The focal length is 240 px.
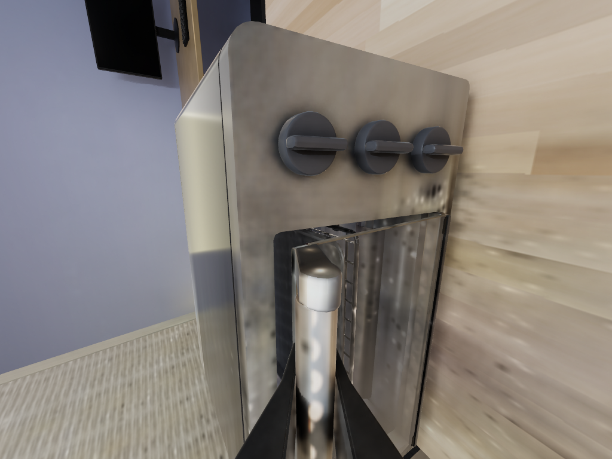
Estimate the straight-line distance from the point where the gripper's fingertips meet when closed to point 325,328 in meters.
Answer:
0.054

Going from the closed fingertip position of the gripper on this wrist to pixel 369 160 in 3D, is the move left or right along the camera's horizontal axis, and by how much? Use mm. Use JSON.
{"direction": "right", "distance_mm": 38}

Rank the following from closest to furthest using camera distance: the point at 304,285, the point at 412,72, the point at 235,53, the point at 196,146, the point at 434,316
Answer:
the point at 304,285, the point at 235,53, the point at 412,72, the point at 196,146, the point at 434,316

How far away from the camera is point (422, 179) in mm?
206

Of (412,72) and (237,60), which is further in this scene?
(412,72)

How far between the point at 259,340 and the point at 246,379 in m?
0.032

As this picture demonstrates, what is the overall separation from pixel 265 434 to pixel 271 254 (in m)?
0.088

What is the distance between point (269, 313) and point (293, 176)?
0.303 ft

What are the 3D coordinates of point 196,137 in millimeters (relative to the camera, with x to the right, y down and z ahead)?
(-94, -80, 210)

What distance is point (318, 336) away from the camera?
10.4 cm

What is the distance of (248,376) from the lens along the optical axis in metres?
0.168

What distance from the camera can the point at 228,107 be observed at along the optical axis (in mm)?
130

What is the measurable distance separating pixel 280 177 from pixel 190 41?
1721mm

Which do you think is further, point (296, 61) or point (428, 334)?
point (428, 334)

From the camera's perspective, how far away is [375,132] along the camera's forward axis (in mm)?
160

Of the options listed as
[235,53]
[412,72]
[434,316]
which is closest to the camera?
[235,53]

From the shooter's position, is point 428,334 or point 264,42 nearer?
point 264,42

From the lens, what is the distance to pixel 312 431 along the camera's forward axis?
0.118 metres

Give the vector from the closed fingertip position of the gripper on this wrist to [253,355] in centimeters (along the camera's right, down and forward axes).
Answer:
(-4.1, 1.2, 1.7)

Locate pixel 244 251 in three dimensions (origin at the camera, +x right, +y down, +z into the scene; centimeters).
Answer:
(-3.7, 1.3, 14.7)

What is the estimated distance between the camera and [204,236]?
0.241 meters

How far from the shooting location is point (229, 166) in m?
0.142

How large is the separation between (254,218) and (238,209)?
0.037 feet

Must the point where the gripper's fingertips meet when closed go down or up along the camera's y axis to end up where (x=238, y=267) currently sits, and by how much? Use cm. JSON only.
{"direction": "up", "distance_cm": 5.0}

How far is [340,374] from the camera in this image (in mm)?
123

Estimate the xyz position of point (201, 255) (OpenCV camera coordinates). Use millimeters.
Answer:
(-118, 29, 273)

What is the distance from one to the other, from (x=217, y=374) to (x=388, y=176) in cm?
27.8
